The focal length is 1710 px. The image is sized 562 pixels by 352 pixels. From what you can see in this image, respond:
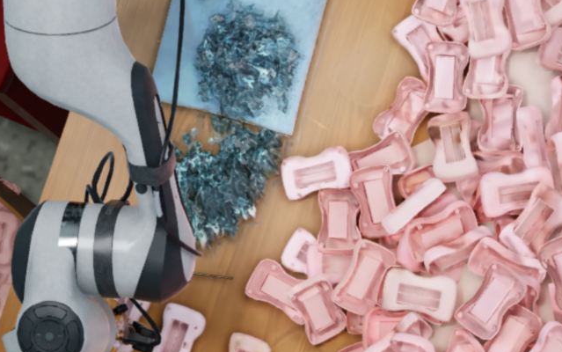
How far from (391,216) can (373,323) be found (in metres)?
0.132

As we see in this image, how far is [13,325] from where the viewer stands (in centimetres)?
210.7

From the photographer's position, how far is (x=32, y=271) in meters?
1.735

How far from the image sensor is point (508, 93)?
2058mm

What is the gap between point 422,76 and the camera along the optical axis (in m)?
2.070

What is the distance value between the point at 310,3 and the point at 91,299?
0.517 meters

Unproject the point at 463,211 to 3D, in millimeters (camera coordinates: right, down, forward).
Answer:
(214, 42, 2011)

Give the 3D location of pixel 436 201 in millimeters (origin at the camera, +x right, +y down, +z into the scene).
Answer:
(182, 30, 2005)

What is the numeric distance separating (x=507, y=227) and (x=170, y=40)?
1.554 feet

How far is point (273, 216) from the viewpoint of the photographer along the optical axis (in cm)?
208.9

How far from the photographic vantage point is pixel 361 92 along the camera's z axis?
2.089m

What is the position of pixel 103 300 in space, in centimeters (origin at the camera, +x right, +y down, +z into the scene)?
(-18.9, 13.3, 182.7)

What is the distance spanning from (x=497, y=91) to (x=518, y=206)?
141mm

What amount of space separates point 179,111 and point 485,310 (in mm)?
450

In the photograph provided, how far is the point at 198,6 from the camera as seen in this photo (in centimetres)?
210.3

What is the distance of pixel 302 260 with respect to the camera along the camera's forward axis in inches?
81.80

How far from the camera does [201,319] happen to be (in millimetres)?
2073

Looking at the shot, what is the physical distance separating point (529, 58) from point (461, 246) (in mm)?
249
